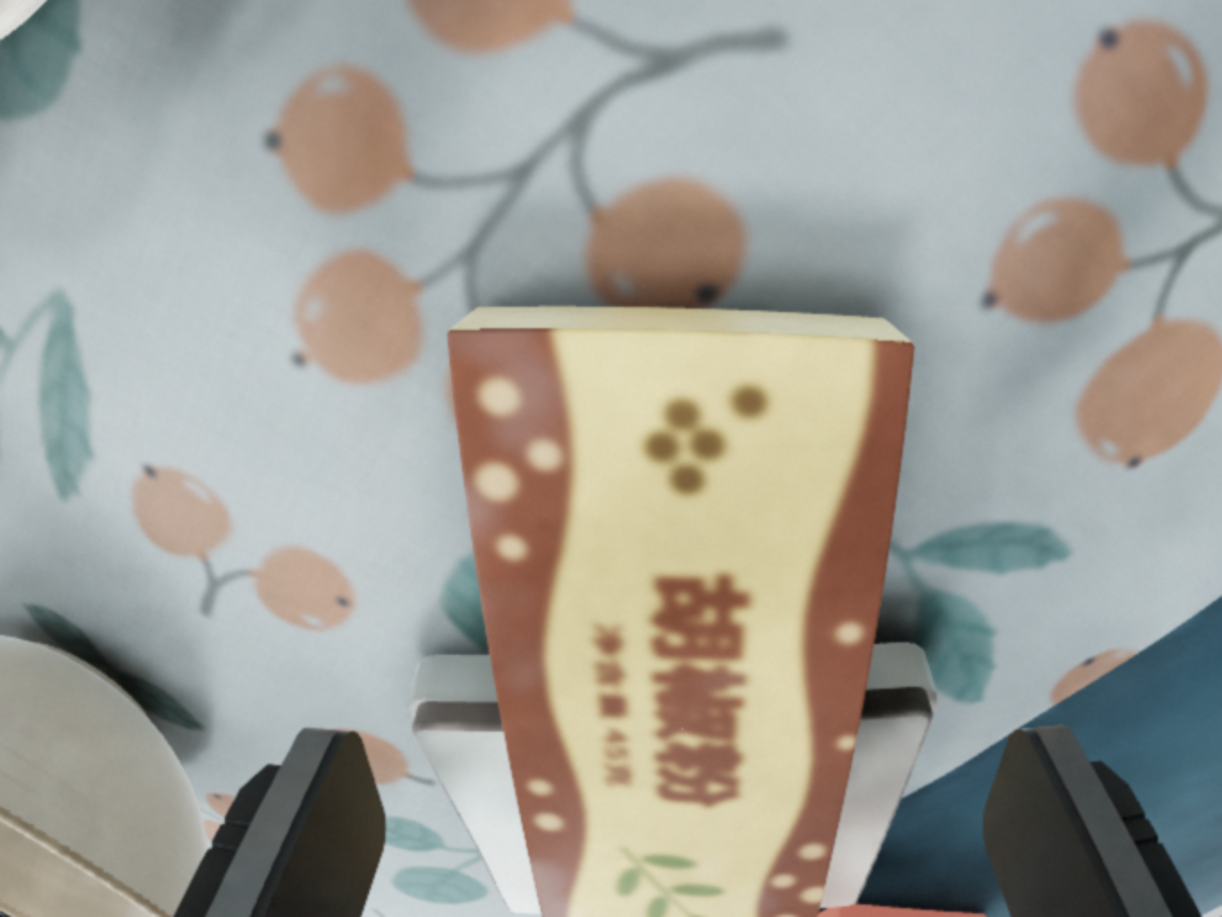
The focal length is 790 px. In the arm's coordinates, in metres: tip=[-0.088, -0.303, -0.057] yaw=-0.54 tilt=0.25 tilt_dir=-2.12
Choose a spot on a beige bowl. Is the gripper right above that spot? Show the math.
Beige bowl: at (2, 739)
Spot straight below the gripper: (685, 679)
Error right in the image ≈ -0.138 m
Error up in the image ≈ -0.016 m
Image right, in the arm's axes = (cos(yaw), sin(yaw)) = (cos(-0.54), sin(-0.54)) = (0.858, -0.514)
Image up, in the arm's axes = (-sin(yaw), cos(yaw)) = (0.514, 0.858)
Move = error right × image right + error up × image up = -0.138 × (0.858, -0.514) + (-0.016) × (0.514, 0.858) = (-0.127, 0.057) m
Goal = tip + move = (-0.088, -0.303) + (-0.127, 0.057) = (-0.215, -0.246) m
Length of the move = √((-0.127)² + 0.057²) = 0.139 m
Lined up (within 0.02 m)? 0.139 ≥ 0.02, so no
